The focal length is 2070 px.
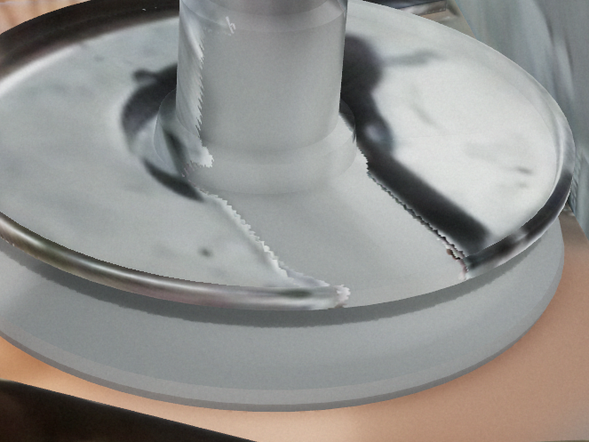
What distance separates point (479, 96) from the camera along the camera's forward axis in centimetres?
51.2

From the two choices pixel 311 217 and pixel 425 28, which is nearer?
pixel 311 217

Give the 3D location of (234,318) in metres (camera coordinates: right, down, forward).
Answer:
(-0.013, 0.021, 0.451)

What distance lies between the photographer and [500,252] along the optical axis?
0.44m

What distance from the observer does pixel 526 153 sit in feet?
1.60

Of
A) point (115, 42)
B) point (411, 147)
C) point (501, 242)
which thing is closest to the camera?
point (501, 242)

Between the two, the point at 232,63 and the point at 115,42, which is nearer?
the point at 232,63

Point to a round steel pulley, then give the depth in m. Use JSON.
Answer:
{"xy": [421, 173], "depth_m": 0.479}

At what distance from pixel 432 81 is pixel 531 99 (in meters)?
0.03

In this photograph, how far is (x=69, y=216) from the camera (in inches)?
17.76

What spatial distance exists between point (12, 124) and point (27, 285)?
0.146ft

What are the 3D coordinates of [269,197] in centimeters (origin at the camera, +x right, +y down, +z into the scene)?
(-0.6, -0.5, 46.7)

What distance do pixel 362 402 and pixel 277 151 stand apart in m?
0.06

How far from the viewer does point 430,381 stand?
446 millimetres

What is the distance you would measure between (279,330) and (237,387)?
0.02 m

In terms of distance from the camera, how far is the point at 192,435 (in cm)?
38.9

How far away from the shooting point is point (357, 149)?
0.49 m

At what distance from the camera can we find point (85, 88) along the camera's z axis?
0.50 meters
